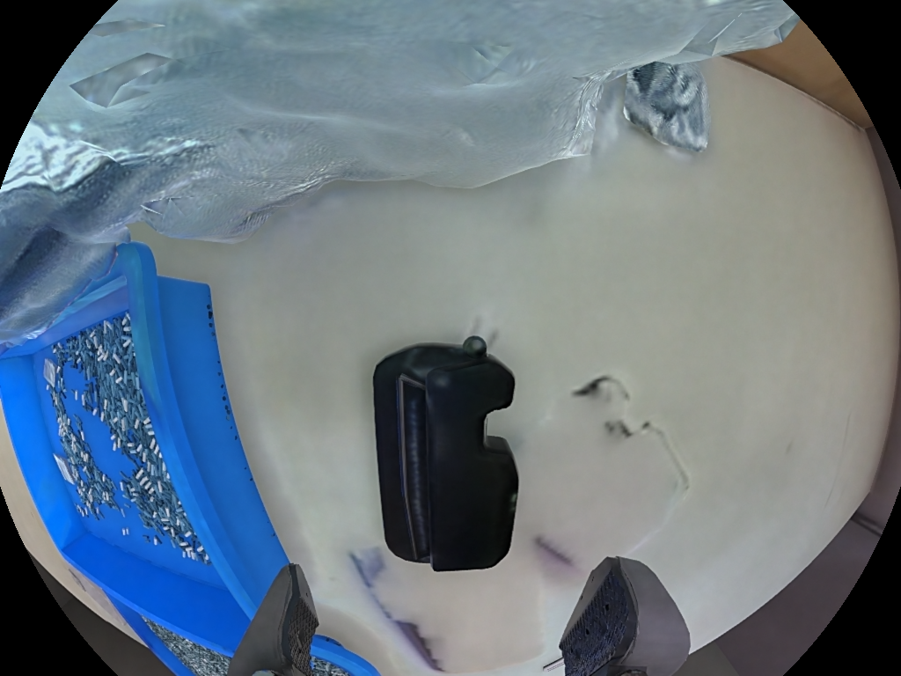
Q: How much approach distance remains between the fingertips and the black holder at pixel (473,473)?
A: 37 millimeters.
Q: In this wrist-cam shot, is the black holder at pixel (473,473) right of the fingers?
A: Yes.
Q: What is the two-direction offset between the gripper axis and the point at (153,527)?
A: Left: 238 millimeters, down: 91 millimeters.
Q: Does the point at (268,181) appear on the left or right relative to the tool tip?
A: Left.
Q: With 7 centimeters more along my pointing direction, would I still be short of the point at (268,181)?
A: No.
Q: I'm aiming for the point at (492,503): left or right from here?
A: Right.
